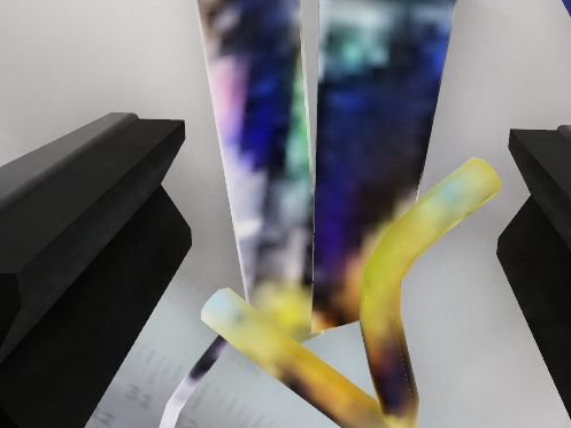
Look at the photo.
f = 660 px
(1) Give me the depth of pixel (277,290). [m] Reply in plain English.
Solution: Pixel (277,290) has a depth from the camera of 0.109 metres.
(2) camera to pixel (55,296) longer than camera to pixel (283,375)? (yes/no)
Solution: No
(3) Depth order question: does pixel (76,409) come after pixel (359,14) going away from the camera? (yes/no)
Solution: No
